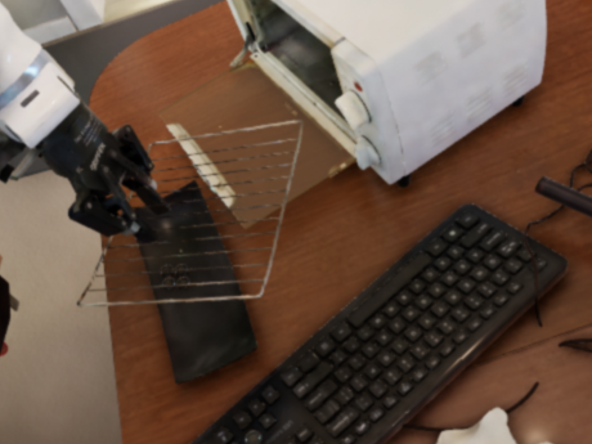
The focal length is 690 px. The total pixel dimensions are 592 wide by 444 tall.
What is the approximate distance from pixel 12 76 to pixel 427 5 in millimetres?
416

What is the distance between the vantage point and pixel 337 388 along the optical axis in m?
0.70

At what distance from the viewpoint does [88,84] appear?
7.998 feet

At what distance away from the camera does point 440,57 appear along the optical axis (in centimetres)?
73.1

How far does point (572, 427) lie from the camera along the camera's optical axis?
2.115 ft

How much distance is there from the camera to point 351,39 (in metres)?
0.72

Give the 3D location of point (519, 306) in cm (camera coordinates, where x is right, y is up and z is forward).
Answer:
(21.8, -8.4, 70.0)

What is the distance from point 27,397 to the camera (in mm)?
1753

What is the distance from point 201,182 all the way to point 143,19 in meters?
1.82

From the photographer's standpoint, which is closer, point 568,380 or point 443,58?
point 568,380

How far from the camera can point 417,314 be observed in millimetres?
726

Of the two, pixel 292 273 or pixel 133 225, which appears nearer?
pixel 133 225

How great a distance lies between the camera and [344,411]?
2.244 feet

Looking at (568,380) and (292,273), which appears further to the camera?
(292,273)

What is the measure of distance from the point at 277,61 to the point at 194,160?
0.641 feet

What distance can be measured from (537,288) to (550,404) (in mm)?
113

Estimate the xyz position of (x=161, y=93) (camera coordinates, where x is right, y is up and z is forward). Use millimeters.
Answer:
(-215, 204, 1087)
